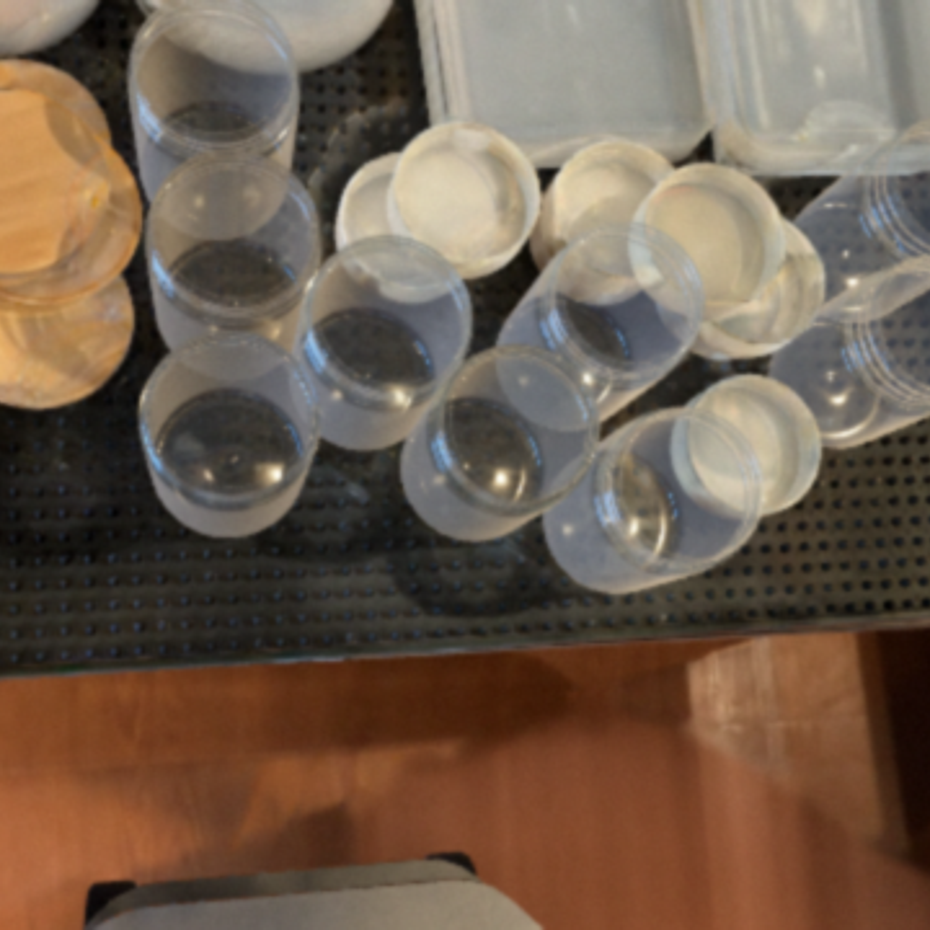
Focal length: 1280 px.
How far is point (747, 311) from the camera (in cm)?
55.4
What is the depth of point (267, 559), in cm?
52.5
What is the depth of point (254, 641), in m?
0.517
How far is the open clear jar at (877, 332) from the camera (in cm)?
50.7
